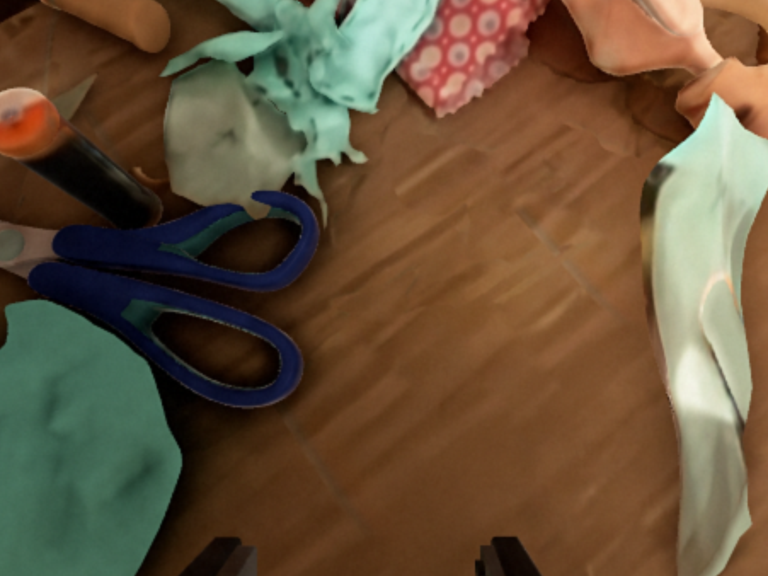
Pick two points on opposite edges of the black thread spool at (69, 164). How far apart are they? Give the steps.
Real size ≈ 1.9 cm
Edge pixels: (56, 186), (87, 138)
Size in the image = √((87 - 56)² + (186 - 138)²) = 57 px
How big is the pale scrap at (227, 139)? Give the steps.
Real size ≈ 6.0 cm
Edge pixels: (166, 109), (292, 171)
Size in the image = √((292 - 166)² + (171 - 109)²) = 140 px
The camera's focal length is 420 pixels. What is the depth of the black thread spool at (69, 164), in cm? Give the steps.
Distance from the camera = focal length × real size / size in the image = 420 × 1.9 / 57 = 14.0 cm
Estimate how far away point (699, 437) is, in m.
0.134
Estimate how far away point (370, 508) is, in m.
0.148
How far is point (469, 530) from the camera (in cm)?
14.6
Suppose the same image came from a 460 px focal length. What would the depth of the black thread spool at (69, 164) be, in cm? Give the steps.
Distance from the camera = focal length × real size / size in the image = 460 × 1.9 / 57 = 15.3 cm
